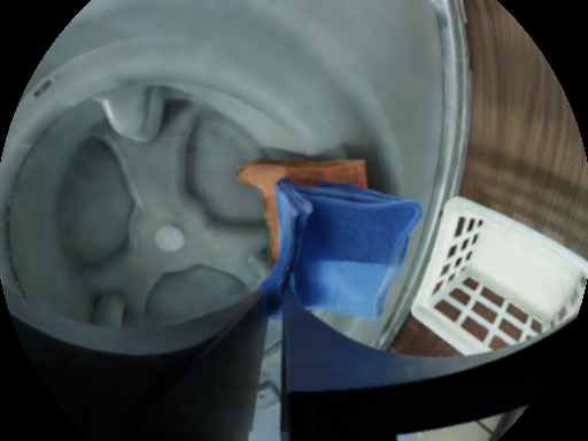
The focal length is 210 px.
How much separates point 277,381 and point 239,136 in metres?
0.227

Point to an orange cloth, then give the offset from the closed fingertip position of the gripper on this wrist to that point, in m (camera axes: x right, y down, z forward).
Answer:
[253,173], offset (-0.017, -0.068, 0.027)

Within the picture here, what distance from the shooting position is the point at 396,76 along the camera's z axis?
0.067 metres

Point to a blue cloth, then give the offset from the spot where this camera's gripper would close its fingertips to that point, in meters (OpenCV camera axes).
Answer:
(364, 238), offset (0.043, -0.029, -0.007)

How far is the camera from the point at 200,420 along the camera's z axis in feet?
0.068

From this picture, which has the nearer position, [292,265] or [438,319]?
[292,265]

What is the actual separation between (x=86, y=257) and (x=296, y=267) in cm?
19.7

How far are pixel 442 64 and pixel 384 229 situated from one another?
11.6 centimetres

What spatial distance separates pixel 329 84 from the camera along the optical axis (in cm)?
6.4

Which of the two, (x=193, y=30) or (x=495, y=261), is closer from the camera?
(x=193, y=30)

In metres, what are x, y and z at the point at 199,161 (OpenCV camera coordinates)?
(-0.078, -0.049, 0.154)

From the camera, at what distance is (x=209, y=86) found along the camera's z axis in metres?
0.065

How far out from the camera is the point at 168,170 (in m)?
0.131

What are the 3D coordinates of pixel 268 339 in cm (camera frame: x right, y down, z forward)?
(-2.5, 11.4, 17.4)

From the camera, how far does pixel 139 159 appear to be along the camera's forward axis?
4.56 inches

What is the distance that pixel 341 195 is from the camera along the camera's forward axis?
0.092 meters

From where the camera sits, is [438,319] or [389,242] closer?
[389,242]

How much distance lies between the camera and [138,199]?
0.127m

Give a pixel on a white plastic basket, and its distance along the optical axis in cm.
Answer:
(513,275), 9.4 cm

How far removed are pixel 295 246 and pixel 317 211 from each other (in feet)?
0.083
